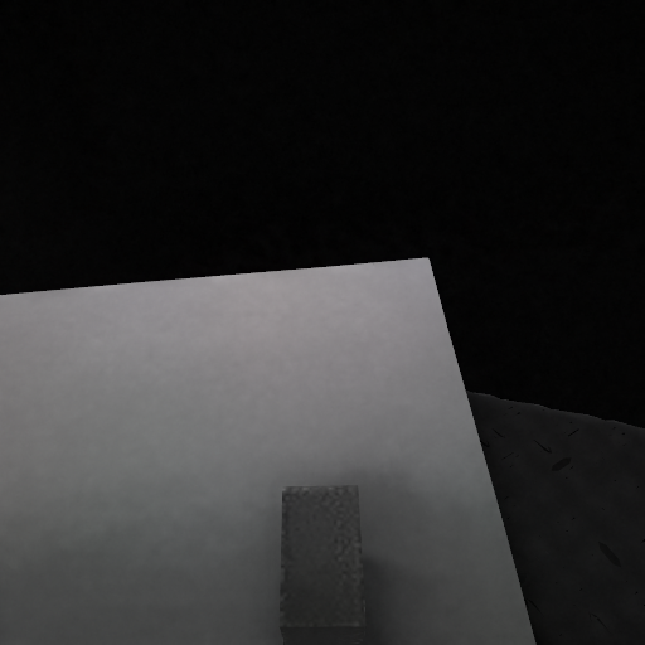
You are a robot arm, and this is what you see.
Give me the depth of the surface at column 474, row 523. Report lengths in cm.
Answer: 12.8 centimetres
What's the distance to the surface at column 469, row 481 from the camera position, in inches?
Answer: 5.2 inches
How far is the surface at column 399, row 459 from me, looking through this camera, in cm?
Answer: 13.7 centimetres
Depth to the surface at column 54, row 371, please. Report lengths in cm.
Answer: 15.2 centimetres
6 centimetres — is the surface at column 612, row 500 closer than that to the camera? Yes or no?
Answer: no
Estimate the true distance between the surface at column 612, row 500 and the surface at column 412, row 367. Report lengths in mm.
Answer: 50 millimetres
